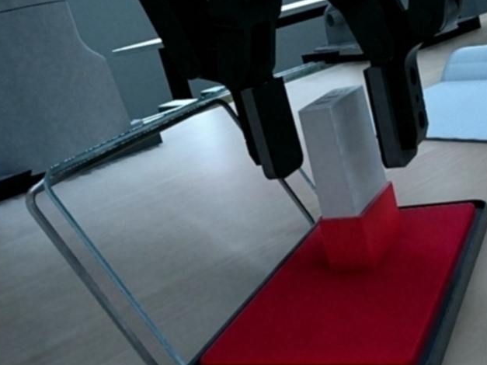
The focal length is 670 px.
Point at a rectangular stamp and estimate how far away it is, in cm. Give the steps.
Pixel: (361, 235)
Opposite edges: (329, 91), (370, 269)
Size in the image = √((370 − 329)² + (269 − 91)²) = 183 px
Physical size ≈ 6.8 cm
Depth = focal length × physical size ÷ size in the image = 670 × 6.8 ÷ 183 = 24.9 cm
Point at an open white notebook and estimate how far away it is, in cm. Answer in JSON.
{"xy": [483, 81], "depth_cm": 56.4}
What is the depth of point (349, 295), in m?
0.232
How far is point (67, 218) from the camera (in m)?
0.204
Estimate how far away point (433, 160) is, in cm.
39.1
